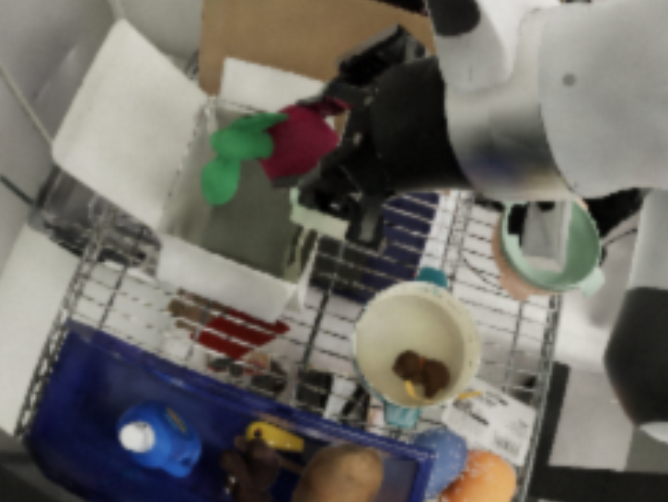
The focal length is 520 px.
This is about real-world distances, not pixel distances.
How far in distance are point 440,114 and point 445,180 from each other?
0.123ft

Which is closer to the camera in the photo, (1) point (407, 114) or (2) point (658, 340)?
(2) point (658, 340)

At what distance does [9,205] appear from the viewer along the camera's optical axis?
1.190 meters

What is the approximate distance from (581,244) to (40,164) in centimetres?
132.7

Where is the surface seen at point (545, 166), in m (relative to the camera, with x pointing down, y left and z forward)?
(-0.032, -0.082, 0.189)

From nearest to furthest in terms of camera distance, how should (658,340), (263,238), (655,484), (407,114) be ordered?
(658,340) < (407,114) < (263,238) < (655,484)

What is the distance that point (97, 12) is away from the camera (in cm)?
125.6

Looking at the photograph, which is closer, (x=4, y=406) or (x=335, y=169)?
(x=335, y=169)

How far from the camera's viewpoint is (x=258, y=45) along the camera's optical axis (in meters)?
0.486

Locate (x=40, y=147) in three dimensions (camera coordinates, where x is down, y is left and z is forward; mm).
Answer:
(-244, 802, 1247)

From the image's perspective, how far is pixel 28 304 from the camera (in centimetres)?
122.3

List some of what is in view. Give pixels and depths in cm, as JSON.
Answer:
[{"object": "pink toy radish", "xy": [247, 136], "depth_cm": 34.3}, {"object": "white bowl", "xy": [418, 307], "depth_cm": 55.8}]

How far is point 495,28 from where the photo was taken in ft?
0.593

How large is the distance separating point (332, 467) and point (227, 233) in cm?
22.6

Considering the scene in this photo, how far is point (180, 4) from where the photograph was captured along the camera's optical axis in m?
1.253

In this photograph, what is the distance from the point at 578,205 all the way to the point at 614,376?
1.287 ft

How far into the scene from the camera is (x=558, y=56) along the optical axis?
16.9cm

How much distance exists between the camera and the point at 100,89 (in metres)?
0.377
